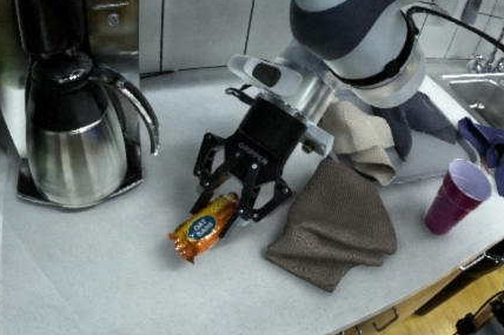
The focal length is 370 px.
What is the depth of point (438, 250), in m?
0.53
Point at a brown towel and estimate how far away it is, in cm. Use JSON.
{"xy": [346, 222], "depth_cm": 52.8}
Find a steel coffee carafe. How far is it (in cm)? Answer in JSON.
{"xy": [60, 116], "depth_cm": 42.5}
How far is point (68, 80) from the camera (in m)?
0.41
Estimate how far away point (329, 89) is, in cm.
41.2
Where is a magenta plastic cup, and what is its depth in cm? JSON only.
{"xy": [464, 174], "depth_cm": 53.2}
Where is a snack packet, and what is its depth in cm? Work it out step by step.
Location: (207, 226)
Endpoints: (198, 211), (219, 238)
Span in the image = sqrt((219 - 198)^2 + (238 - 211)^2) = 34 px
Physical span: about 4.3 cm
Distance from the camera = focal length * physical span / span in the image = 370 * 4.3 / 34 = 46.8 cm
